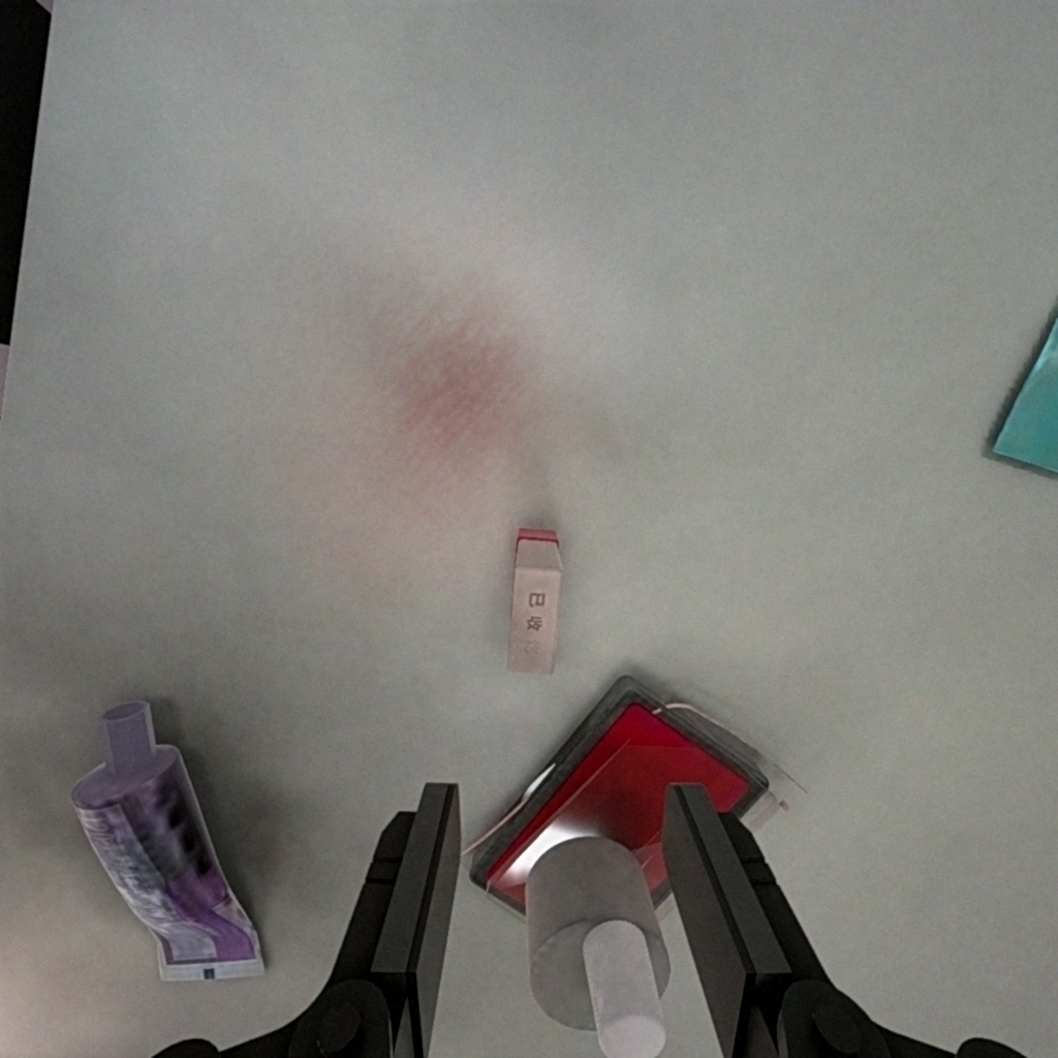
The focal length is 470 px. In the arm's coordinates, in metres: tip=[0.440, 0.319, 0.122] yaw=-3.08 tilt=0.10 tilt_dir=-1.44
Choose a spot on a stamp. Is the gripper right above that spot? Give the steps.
Stamp: at (537, 602)
Where the gripper would land: (547, 631)
Error right in the picture ≈ -0.005 m
Error up in the picture ≈ 0.035 m
Picture right, in the arm's axes = (cos(yaw), sin(yaw)) = (cos(-3.08), sin(-3.08)) = (-0.998, -0.062)
Picture up, in the arm's axes = (-sin(yaw), cos(yaw)) = (0.062, -0.998)
Move = error right × picture right + error up × picture up = -0.005 × (-0.998, -0.062) + 0.035 × (0.062, -0.998) = (0.007, -0.035) m
New position = tip + move = (0.440, 0.319) + (0.007, -0.035) = (0.447, 0.284) m
Distance to move = √(0.007² + (-0.035)²) = 0.036 m
Lined up (within 0.02 m)? 0.036 ≥ 0.02, so no
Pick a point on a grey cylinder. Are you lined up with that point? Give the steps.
Grey cylinder: at (600, 891)
Where the gripper would land: (547, 631)
Error right in the picture ≈ 0.021 m
Error up in the picture ≈ -0.087 m
Picture right, in the arm's axes = (cos(yaw), sin(yaw)) = (cos(-3.08), sin(-3.08)) = (-0.998, -0.062)
Picture up, in the arm's axes = (-sin(yaw), cos(yaw)) = (0.062, -0.998)
Move = error right × picture right + error up × picture up = 0.021 × (-0.998, -0.062) + (-0.087) × (0.062, -0.998) = (-0.026, 0.086) m
New position = tip + move = (0.440, 0.319) + (-0.026, 0.086) = (0.414, 0.405) m
Distance to move = √((-0.026)² + 0.086²) = 0.090 m
Lined up (within 0.02 m)? 0.090 ≥ 0.02, so no
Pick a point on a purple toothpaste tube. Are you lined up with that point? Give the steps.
Purple toothpaste tube: at (154, 866)
Where the gripper would land: (547, 631)
Error right in the picture ≈ -0.167 m
Error up in the picture ≈ -0.095 m
Picture right, in the arm's axes = (cos(yaw), sin(yaw)) = (cos(-3.08), sin(-3.08)) = (-0.998, -0.062)
Picture up, in the arm's axes = (-sin(yaw), cos(yaw)) = (0.062, -0.998)
Move = error right × picture right + error up × picture up = -0.167 × (-0.998, -0.062) + (-0.095) × (0.062, -0.998) = (0.161, 0.105) m
New position = tip + move = (0.440, 0.319) + (0.161, 0.105) = (0.601, 0.424) m
Distance to move = √(0.161² + 0.105²) = 0.192 m
Lined up (within 0.02 m)? 0.192 ≥ 0.02, so no
